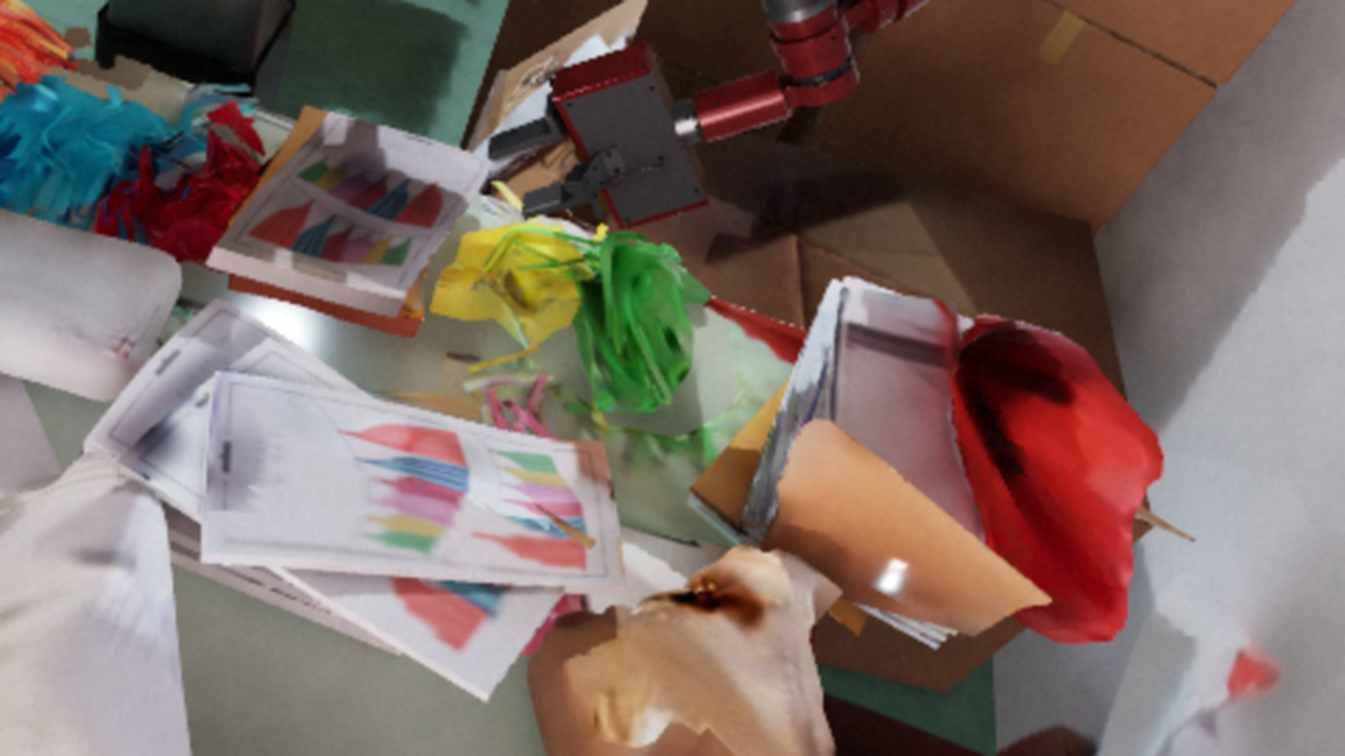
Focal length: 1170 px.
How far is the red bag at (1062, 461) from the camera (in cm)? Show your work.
Physical size ≈ 30.4 cm
Opposite edges: (1021, 321), (1114, 635)
Apparent size = √((1114 - 1021)² + (635 - 321)²) = 327 px
Distance = focal length × physical size / apparent size = 1170 × 30.4 / 327 = 108.8 cm
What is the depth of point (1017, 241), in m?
2.09
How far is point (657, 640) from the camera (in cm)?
83.4
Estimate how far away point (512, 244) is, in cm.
114.0
